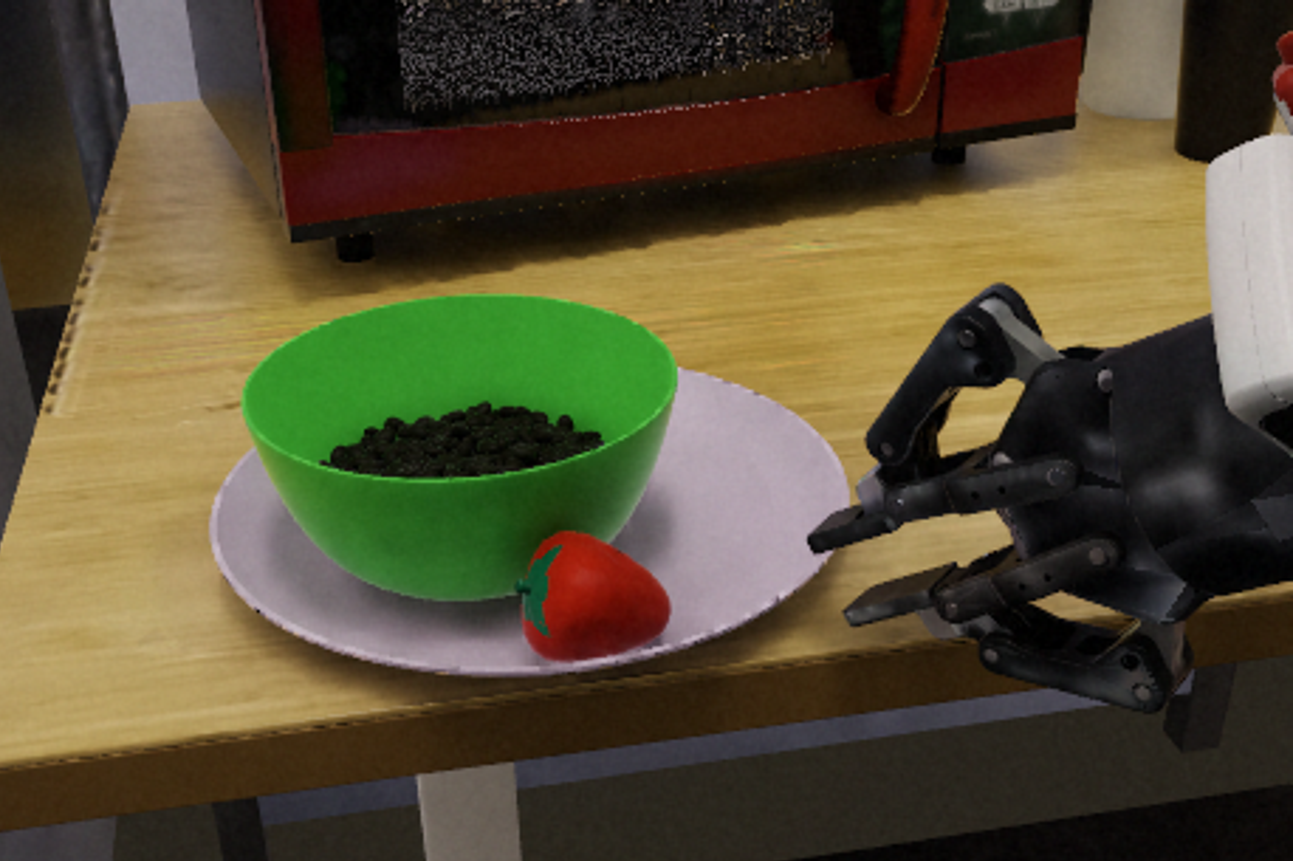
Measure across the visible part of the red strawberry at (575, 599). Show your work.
Actual span ≈ 4.6 cm
Opposite edges: (528, 568), (643, 645)
Span in the image = √((643 − 528)² + (645 − 568)²) = 138 px
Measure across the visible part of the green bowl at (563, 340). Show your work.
Actual span ≈ 13.8 cm
Opposite edges: (254, 447), (659, 447)
Span in the image = 659 − 254 = 405 px
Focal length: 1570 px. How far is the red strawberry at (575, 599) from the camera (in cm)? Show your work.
Distance = focal length × actual span / span in the image = 1570 × 4.6 / 138 = 52.3 cm
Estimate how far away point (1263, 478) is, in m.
0.38
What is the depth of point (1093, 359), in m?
0.44
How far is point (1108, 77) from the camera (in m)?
1.05
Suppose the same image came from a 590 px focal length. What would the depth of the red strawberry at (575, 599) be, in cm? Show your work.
Distance = focal length × actual span / span in the image = 590 × 4.6 / 138 = 19.7 cm
